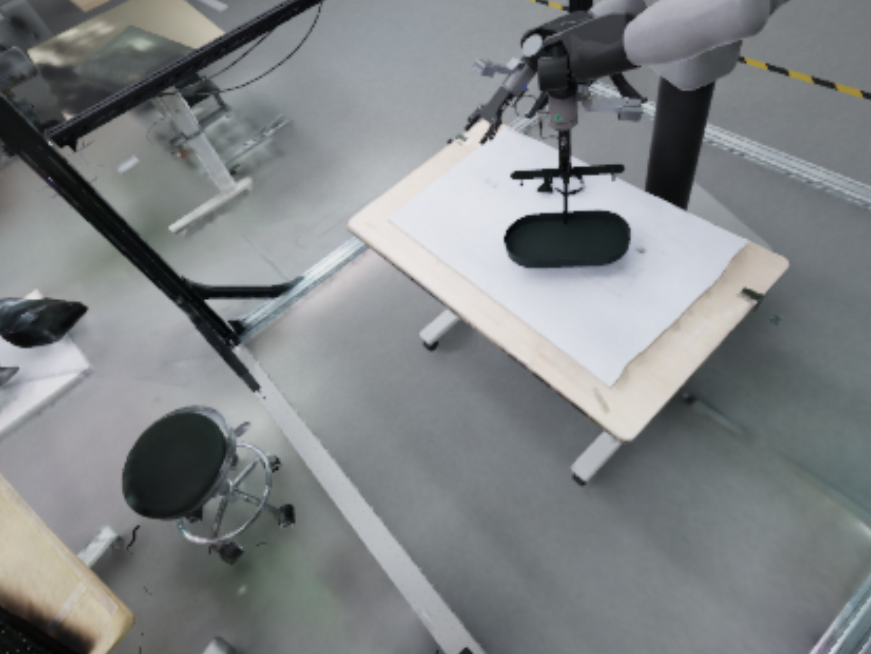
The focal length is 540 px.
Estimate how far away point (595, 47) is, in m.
0.917
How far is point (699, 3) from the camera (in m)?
0.767
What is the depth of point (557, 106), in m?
1.065
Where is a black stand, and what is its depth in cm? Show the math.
Pixel: (595, 243)
Edges: (510, 225), (627, 225)
Span in the image = 627 − 510 = 117 px
True span ≈ 28.5 cm
Depth = focal length × true span ÷ span in the image = 540 × 28.5 ÷ 117 = 131.5 cm
